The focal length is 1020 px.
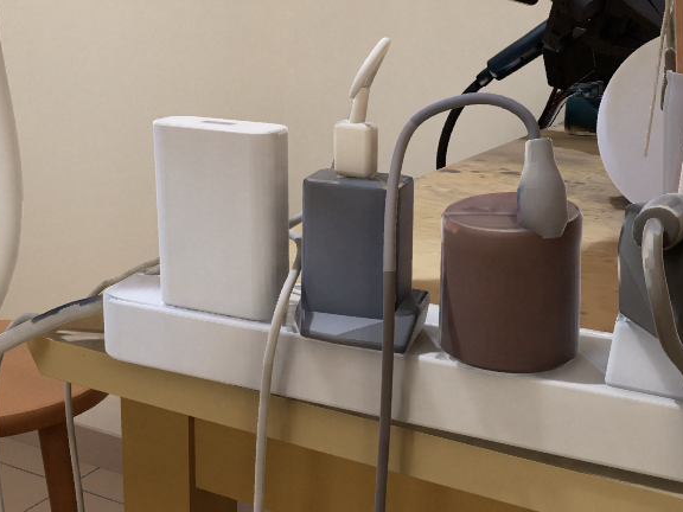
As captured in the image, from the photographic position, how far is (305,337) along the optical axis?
1.198 ft

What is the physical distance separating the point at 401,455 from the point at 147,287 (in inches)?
5.02

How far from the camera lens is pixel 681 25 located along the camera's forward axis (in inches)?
18.98

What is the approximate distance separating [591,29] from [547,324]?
560mm

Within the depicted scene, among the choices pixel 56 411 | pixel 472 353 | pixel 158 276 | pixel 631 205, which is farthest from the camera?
pixel 56 411

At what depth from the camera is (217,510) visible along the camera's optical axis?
1.556 ft

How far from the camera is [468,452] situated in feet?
1.170

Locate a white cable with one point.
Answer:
(297,267)

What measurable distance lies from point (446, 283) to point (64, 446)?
0.885 m

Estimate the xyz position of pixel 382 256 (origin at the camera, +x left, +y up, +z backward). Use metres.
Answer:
(-0.014, 0.000, -0.352)

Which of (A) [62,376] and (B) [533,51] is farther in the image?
(B) [533,51]

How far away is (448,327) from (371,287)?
30 millimetres

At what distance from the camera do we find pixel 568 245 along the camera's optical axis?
33.4 cm

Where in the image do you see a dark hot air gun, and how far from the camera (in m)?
(517,50), 1.091 m

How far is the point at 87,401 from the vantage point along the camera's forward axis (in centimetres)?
111.5

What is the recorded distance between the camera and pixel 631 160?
65.0 cm

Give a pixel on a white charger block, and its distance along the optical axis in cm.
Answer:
(210,270), 38.3 cm

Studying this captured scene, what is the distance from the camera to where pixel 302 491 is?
426mm

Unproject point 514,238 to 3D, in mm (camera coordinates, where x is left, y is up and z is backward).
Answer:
(-55, 5, -326)

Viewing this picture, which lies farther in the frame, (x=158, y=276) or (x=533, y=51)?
(x=533, y=51)
